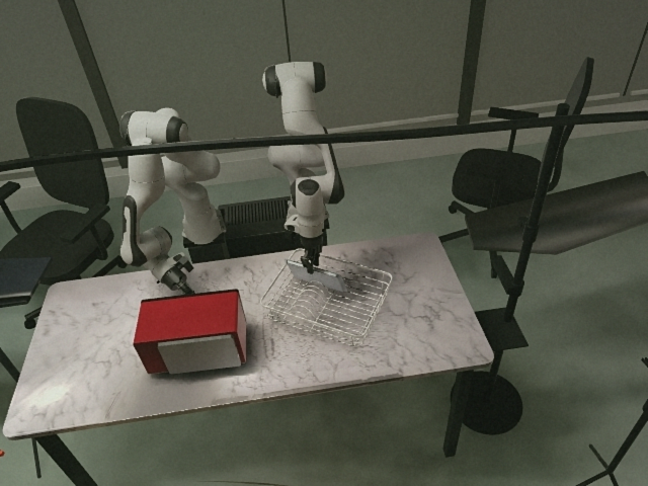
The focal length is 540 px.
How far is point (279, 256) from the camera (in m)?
2.186
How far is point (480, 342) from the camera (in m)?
1.818
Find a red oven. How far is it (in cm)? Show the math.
Pixel: (208, 332)
Edge pixels: (133, 339), (245, 326)
Size in the image = √((245 - 133)² + (339 - 326)²) = 113 px
True size ≈ 35.6 cm
Distance from the camera = focal length × true size / size in the image = 540 × 35.6 / 113 = 170.1 cm
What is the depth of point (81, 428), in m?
1.688
